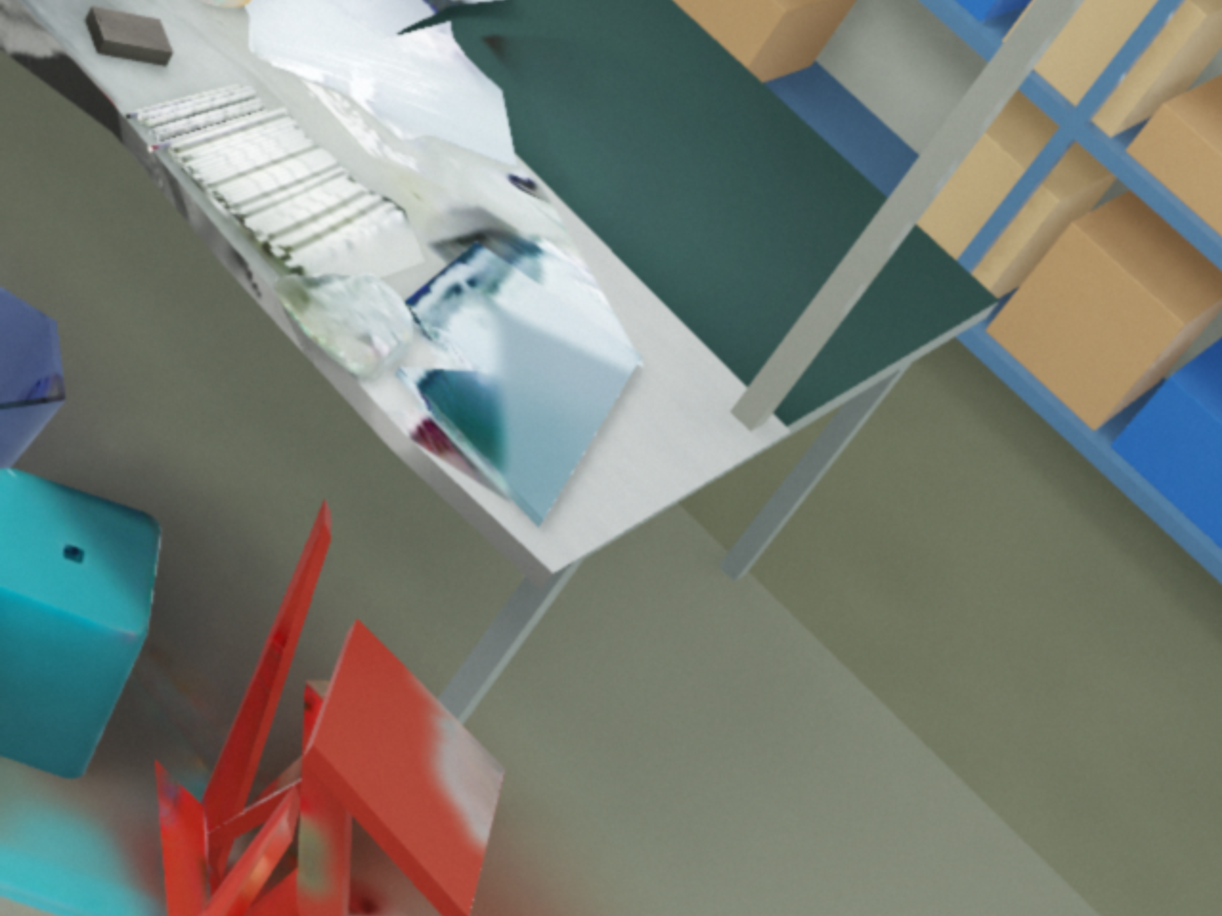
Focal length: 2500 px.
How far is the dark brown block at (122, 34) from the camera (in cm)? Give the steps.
Actual size ≈ 10.6 cm
Edges: (88, 28), (169, 44)
Size in the image = sqrt((169 - 88)^2 + (44 - 28)^2) = 83 px
Distance from the camera = focal length * actual size / size in the image = 2500 * 10.6 / 83 = 319.3 cm
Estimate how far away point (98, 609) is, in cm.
315.5
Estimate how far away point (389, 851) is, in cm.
291.8
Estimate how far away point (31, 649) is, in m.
3.148
